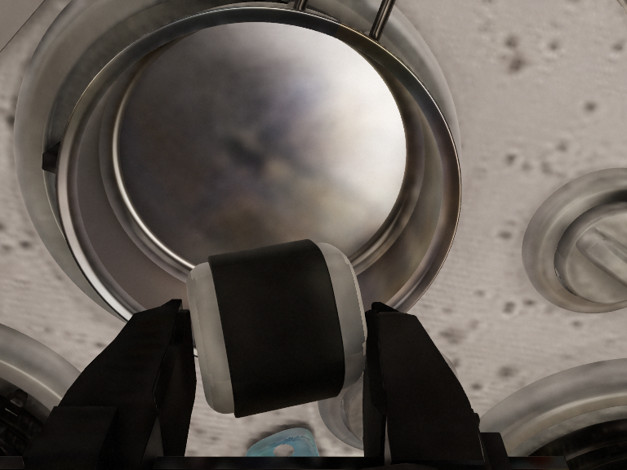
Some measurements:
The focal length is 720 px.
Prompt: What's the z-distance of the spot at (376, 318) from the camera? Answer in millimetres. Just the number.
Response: 145

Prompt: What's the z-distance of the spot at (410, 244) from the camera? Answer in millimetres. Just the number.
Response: 197

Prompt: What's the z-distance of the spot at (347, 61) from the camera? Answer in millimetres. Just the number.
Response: 185

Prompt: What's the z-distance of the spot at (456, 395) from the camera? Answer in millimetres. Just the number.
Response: 122

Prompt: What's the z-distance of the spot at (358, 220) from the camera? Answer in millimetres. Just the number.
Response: 208

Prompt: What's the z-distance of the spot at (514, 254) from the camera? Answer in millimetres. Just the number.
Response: 239

